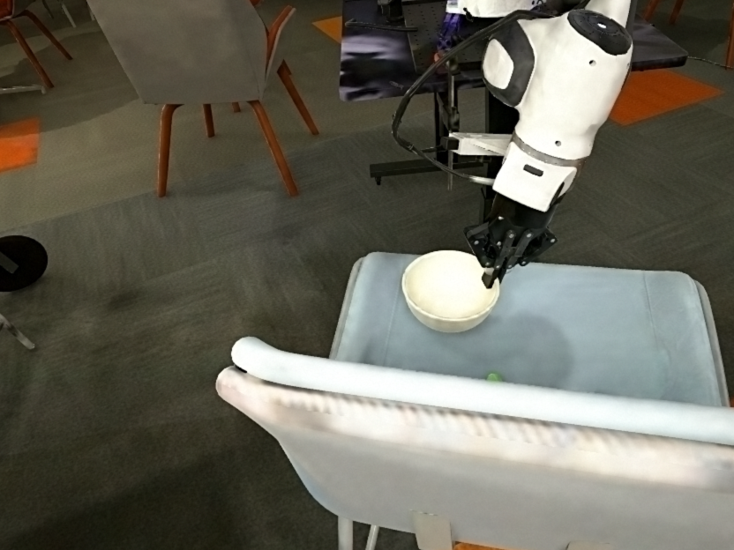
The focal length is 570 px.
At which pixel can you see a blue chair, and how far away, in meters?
[711,482], 0.313 meters

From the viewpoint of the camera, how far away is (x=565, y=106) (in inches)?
22.38

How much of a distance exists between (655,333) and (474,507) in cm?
41.4

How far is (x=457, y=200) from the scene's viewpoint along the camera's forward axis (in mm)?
2140

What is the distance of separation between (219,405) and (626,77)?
124.5 centimetres

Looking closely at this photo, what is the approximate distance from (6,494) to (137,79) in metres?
1.375

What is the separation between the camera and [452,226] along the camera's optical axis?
2.019m

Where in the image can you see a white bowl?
[461,299]

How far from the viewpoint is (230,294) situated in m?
1.852

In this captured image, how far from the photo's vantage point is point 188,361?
1.646 meters

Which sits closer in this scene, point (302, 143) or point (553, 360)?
point (553, 360)

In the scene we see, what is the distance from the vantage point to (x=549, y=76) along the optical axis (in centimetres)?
56.9

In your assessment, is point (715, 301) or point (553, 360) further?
point (715, 301)

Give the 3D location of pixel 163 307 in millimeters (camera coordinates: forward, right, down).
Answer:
(1838, -648, 102)

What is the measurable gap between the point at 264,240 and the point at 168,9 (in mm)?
808

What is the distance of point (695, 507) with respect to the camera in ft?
1.176

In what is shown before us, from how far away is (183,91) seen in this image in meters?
2.058

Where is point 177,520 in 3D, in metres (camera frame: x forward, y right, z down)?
(1.288, -0.416, 0.540)

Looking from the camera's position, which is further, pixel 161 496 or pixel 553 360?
pixel 161 496

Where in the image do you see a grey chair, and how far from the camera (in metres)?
(201,41), 1.860 metres
